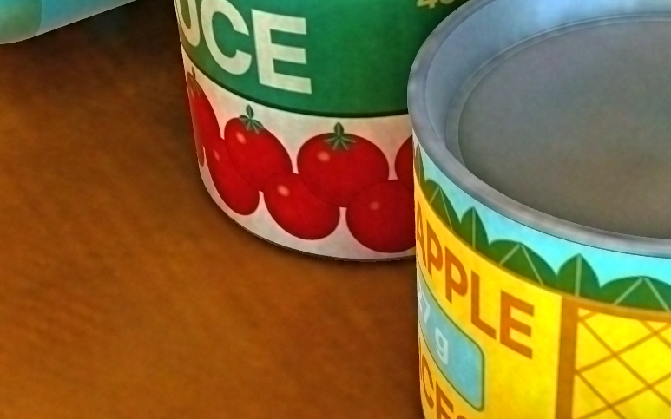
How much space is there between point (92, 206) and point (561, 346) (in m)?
0.116

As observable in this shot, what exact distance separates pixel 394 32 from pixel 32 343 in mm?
79

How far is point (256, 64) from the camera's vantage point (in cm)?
23.0

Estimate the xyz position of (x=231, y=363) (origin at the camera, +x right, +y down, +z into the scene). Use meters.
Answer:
(-0.017, 0.025, 0.234)

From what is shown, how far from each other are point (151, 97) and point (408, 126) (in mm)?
79

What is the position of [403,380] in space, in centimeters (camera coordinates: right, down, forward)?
(1.1, 2.7, 22.9)

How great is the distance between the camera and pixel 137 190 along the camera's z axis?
0.270 meters

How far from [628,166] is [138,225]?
0.343 ft

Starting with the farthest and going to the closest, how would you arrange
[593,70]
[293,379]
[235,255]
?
[235,255] → [293,379] → [593,70]

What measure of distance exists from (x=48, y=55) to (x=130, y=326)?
0.088 meters

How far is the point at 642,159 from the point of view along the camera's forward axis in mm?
188

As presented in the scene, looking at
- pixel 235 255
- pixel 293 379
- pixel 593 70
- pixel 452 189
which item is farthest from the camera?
pixel 235 255

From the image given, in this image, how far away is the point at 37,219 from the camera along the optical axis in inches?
10.43

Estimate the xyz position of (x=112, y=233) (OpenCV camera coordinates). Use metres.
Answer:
(-0.040, 0.004, 0.261)

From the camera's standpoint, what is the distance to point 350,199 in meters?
0.241

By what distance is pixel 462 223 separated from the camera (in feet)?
0.589

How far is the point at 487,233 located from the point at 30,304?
101 mm

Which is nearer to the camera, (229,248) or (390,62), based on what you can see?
(390,62)

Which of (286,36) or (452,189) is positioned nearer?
(452,189)

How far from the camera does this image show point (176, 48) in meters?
0.307

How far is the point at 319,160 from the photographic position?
9.34 inches

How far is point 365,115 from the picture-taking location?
23.0 cm
